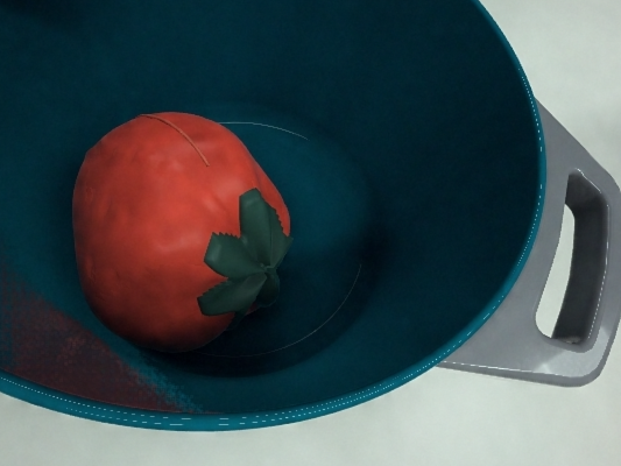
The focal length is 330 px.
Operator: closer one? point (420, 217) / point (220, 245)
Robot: point (220, 245)
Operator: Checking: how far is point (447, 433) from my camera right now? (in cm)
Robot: roughly 11.7 cm
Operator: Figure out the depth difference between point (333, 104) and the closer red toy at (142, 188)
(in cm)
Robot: roughly 5.7 cm
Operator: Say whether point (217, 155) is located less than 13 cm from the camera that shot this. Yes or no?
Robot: yes
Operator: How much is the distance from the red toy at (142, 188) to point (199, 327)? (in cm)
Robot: roughly 3.6 cm
